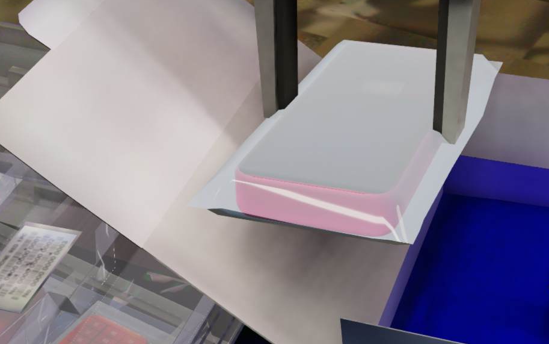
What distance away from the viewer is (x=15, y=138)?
0.974ft

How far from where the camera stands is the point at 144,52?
0.343m

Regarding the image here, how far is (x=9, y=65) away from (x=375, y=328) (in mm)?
1063

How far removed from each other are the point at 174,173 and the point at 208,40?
0.063m

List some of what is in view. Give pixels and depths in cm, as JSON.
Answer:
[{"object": "pink product pack", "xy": [343, 164], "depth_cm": 28.5}, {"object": "printed label paper", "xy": [19, 258], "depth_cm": 62.5}]

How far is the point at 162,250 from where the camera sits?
30.1 cm

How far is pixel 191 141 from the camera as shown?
1.087 ft

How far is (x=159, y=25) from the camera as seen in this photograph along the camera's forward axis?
1.161 ft

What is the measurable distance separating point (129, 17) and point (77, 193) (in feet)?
0.254

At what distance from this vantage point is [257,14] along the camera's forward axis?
31.1 cm

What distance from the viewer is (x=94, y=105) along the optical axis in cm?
31.9

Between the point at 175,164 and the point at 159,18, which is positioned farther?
the point at 159,18

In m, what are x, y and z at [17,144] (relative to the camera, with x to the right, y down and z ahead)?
(-0.073, -0.008, 0.296)

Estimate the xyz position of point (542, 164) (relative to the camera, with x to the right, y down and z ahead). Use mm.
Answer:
(99, -3, 381)

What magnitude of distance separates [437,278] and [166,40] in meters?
0.126

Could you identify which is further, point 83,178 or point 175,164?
point 175,164

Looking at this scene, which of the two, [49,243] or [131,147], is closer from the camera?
[131,147]

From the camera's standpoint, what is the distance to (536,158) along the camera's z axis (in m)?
0.381
